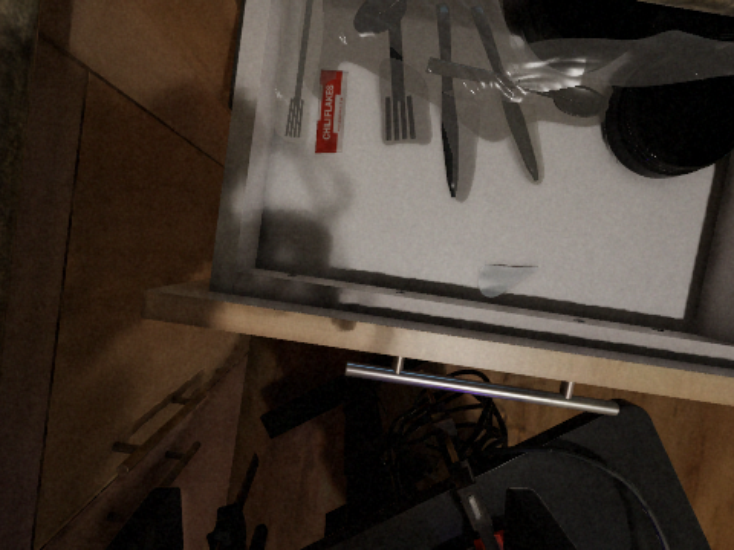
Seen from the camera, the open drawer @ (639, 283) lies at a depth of 31.4 centimeters.
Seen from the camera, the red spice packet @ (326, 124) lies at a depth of 28.8 centimeters.
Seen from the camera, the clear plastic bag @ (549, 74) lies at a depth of 27.4 centimeters.
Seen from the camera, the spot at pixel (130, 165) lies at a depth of 32.7 centimeters.
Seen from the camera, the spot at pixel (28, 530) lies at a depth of 27.0 centimeters.
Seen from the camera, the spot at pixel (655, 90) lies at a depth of 30.0 centimeters.
